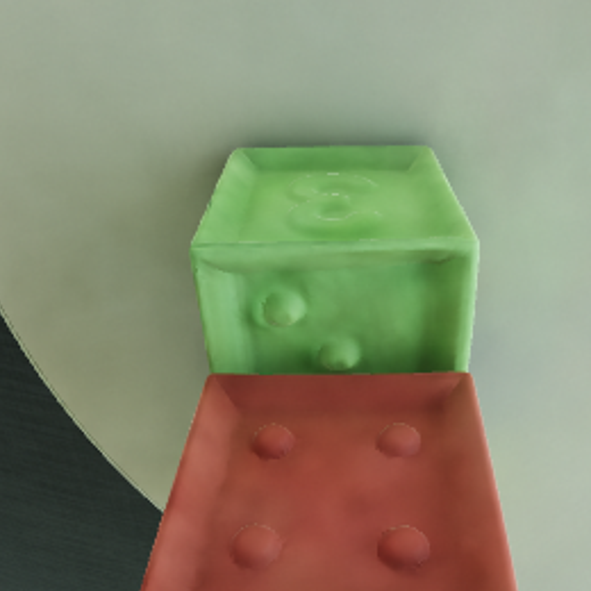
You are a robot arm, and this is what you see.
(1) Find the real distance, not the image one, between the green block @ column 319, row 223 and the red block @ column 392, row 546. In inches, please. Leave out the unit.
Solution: 2.5
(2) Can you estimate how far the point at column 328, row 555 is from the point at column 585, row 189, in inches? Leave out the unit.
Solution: 4.9
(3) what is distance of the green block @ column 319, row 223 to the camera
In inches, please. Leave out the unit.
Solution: 4.5
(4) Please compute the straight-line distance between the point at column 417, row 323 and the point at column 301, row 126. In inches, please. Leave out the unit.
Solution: 2.5
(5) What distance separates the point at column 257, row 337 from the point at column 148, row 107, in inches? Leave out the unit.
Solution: 2.8
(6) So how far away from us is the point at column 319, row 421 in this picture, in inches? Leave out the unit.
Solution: 4.2
